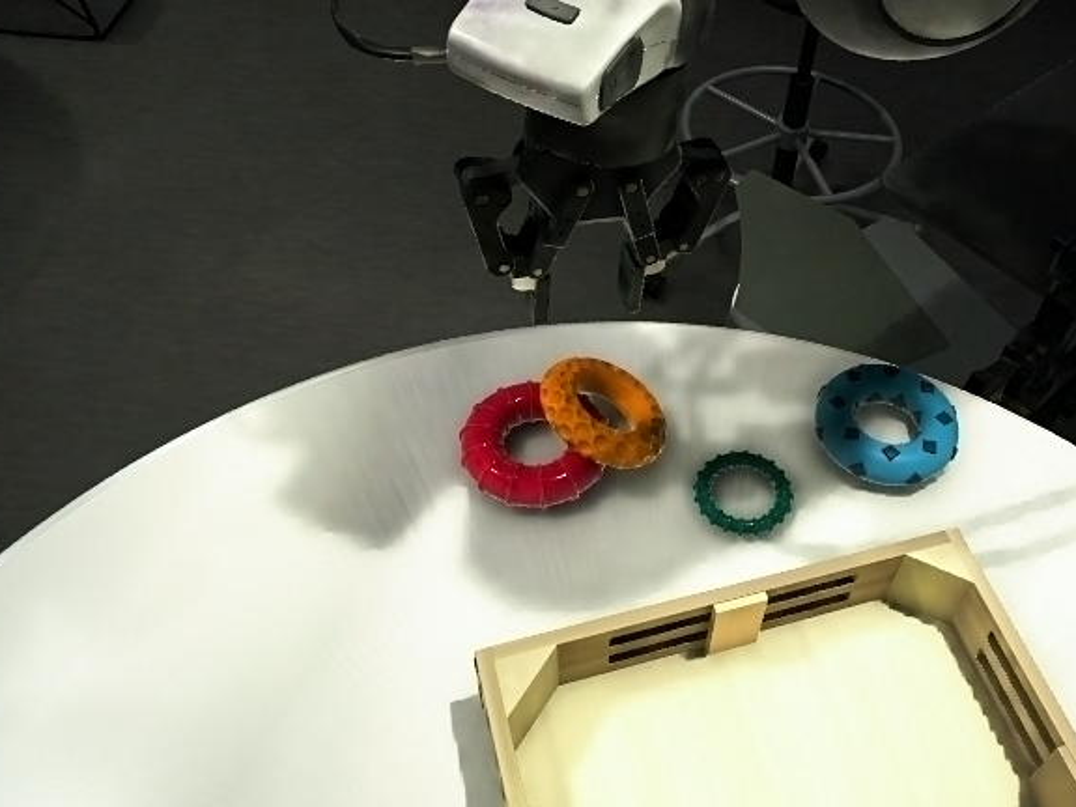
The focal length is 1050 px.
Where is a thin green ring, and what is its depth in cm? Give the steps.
Position in the image: (701, 495)
Edge pixels: (694, 493), (793, 493)
Apparent span = 793 - 694 = 99 px
Actual span ~ 6.3 cm
Depth = focal length * actual span / apparent span = 1050 * 6.3 / 99 = 66.8 cm
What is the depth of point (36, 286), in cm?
213.2
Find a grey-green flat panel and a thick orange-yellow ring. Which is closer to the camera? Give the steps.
Grey-green flat panel: at (826, 290), depth ~ 168.0 cm
Thick orange-yellow ring: at (553, 385), depth ~ 64.8 cm
Compare the depths: 64.8 < 168.0
Closer: thick orange-yellow ring
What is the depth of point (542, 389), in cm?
65.2
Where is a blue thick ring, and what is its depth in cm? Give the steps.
Position in the image: (912, 398)
Edge pixels: (814, 424), (958, 424)
Apparent span = 958 - 814 = 144 px
Actual span ~ 9.5 cm
Depth = focal length * actual span / apparent span = 1050 * 9.5 / 144 = 69.3 cm
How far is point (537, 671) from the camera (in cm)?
52.8
